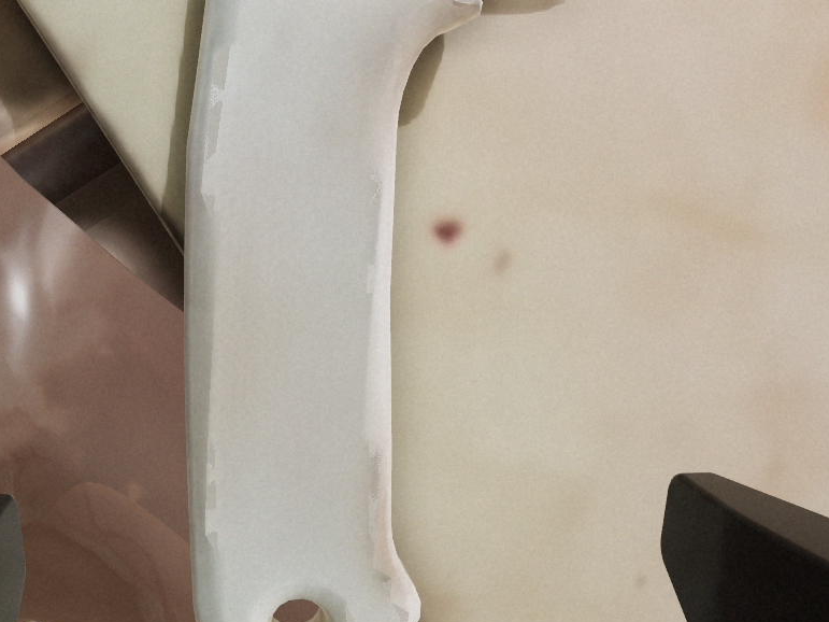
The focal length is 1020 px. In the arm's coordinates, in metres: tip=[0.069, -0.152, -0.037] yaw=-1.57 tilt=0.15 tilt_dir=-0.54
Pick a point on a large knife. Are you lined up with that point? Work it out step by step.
Large knife: at (257, 369)
Where the gripper would land: (290, 402)
Offset right in the image ≈ -0.005 m
Offset up in the image ≈ 0.005 m
Image right, in the arm's axes = (cos(yaw), sin(yaw)) = (cos(-1.57), sin(-1.57)) = (0.001, -1.000)
Image up, in the arm's axes = (-sin(yaw), cos(yaw)) = (1.000, 0.001)
Move = offset right × image right + offset up × image up = -0.005 × (0.001, -1.000) + 0.005 × (1.000, 0.001) = (0.005, 0.005) m
Target = tip + move = (0.069, -0.152) + (0.005, 0.005) = (0.074, -0.147) m
Distance to move = √(0.005² + 0.005²) = 0.007 m
Lined up (within 0.02 m)? 0.007 < 0.02, so yes
